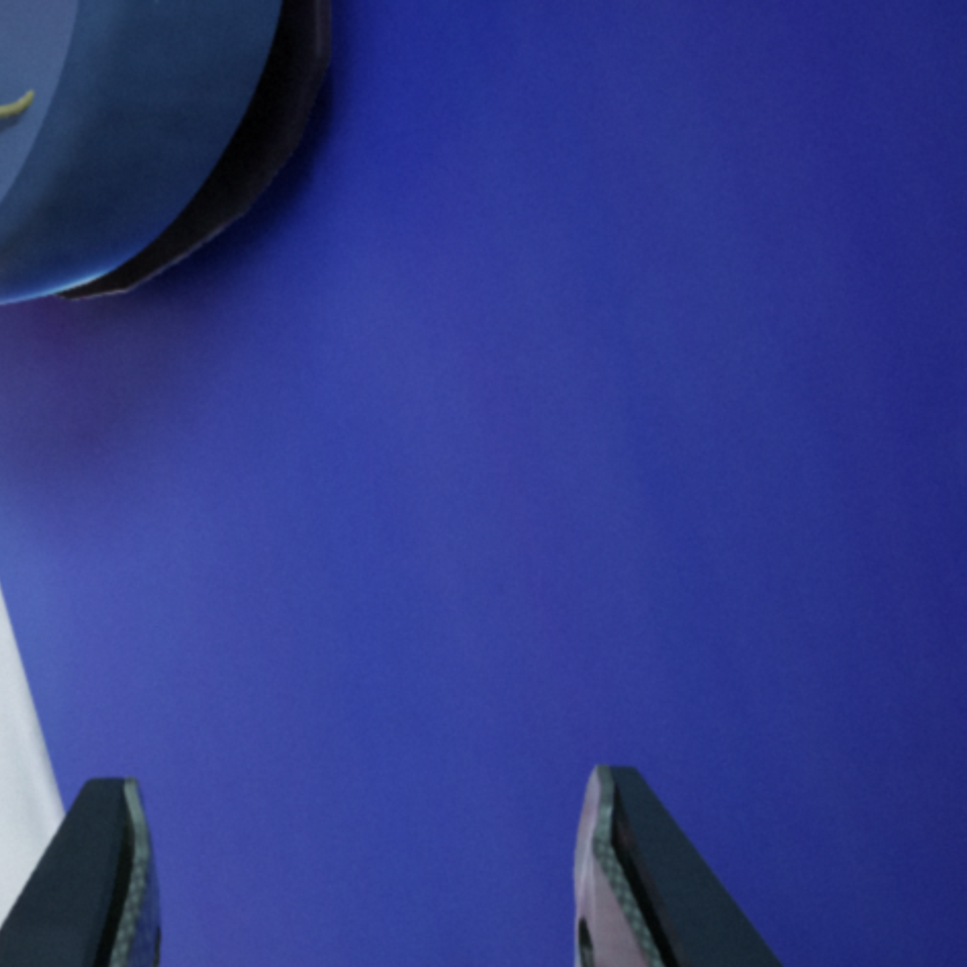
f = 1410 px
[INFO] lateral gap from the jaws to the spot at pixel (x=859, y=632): right: 7 cm
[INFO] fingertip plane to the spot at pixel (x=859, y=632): 6 cm
